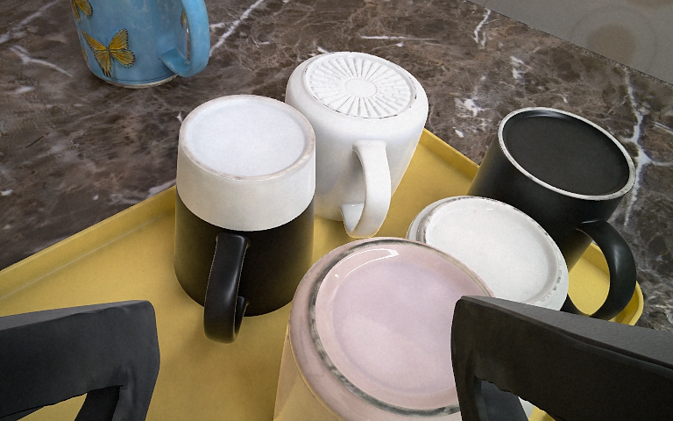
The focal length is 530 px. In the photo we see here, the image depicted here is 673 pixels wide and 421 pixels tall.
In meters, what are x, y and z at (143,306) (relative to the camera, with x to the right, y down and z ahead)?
(-0.033, 0.016, 0.090)

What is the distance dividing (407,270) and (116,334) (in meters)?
0.147

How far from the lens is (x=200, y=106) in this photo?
279mm

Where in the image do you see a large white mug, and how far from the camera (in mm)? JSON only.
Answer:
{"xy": [386, 100], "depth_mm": 335}

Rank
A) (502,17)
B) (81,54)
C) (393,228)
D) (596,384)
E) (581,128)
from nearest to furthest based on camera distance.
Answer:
(596,384) → (581,128) → (393,228) → (81,54) → (502,17)

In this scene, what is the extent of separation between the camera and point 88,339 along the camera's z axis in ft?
0.225

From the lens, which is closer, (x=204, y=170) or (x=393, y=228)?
(x=204, y=170)

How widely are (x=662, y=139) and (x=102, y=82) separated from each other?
51.6 cm

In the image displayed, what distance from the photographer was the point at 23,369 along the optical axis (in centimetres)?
5.4

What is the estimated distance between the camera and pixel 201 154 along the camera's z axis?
259 millimetres

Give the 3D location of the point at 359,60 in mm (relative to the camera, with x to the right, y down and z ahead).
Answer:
(16, -101, 360)

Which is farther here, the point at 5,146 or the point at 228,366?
the point at 5,146

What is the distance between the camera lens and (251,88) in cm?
47.4

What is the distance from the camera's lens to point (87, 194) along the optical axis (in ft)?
1.199

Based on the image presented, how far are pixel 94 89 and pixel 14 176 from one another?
11.1cm

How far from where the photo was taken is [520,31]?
24.53 inches

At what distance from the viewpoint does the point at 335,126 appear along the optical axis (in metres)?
0.313

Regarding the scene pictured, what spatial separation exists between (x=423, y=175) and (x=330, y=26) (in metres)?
0.236
